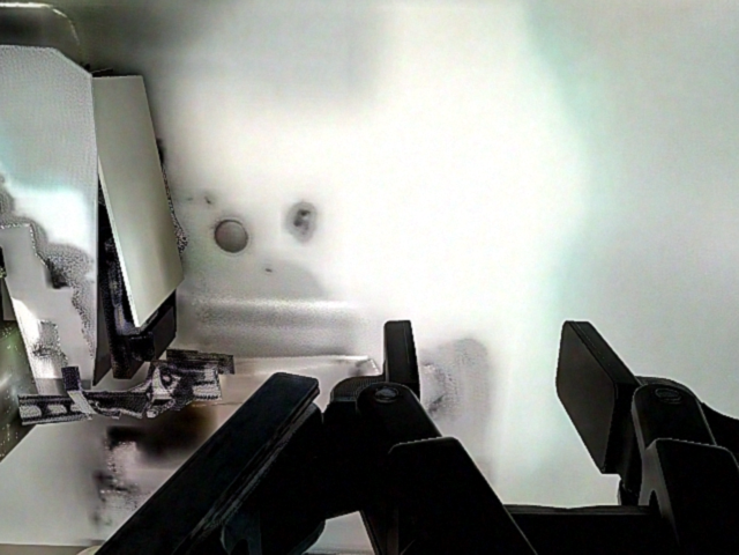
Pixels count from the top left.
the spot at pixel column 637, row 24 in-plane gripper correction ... Right by 16.9 cm, then up by 9.8 cm.
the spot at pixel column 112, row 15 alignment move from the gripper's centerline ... Left by 22.7 cm, then up by 10.5 cm.
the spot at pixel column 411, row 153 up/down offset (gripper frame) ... Up by 0.3 cm.
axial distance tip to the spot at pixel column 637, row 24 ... 35.1 cm.
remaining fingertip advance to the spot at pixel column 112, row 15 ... 35.8 cm.
